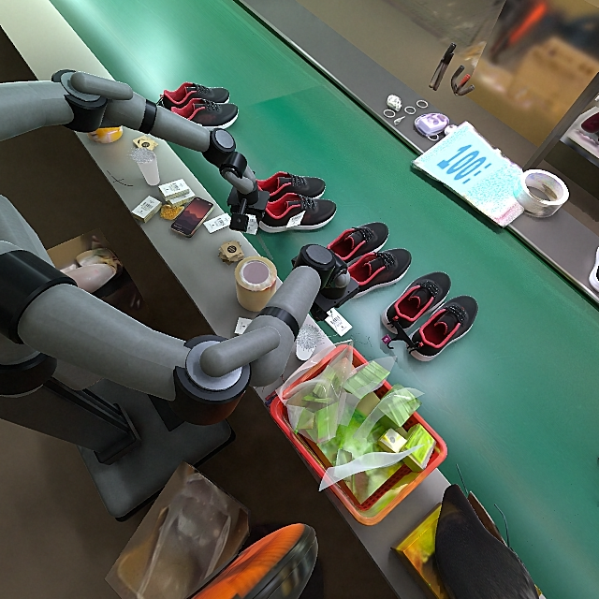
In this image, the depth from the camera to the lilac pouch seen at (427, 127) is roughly 1.5 m.
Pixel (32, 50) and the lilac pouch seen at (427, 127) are 1.6 m apart.
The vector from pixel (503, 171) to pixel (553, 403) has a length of 0.8 m.
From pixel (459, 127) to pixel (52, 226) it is 2.0 m.
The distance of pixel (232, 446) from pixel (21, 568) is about 0.8 m.
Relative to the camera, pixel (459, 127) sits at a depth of 1.5 m.
